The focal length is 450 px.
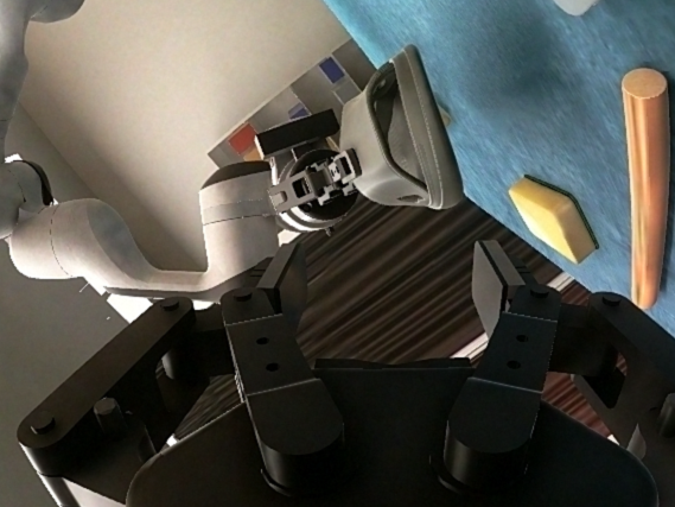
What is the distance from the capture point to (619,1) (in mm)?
156

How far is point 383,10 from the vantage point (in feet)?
1.678

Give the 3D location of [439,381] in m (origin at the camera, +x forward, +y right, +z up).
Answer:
(0.079, 0.019, -0.024)

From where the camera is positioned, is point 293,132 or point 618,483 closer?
point 618,483

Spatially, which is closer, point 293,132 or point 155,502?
point 155,502

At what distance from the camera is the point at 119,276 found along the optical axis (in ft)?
1.791

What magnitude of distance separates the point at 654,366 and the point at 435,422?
47mm

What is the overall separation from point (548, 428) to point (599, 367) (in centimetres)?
4.7

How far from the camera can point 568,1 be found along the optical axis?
6.05 inches

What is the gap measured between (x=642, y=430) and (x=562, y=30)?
23.6cm

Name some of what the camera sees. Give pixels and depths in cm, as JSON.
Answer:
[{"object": "yellow sponge", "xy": [570, 235], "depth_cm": 39.3}, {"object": "dark grey slipper", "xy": [400, 115], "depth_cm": 37.5}, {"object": "stick", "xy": [650, 253], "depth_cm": 25.5}]

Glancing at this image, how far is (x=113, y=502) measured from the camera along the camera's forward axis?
61mm

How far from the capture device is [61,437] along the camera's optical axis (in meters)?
0.064

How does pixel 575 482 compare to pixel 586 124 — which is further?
pixel 586 124

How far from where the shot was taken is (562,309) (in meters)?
0.106

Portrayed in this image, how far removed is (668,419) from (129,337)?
11.3 cm

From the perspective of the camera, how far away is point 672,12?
130mm

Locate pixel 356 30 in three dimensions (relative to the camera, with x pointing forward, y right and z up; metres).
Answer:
(0.750, 0.032, 0.405)
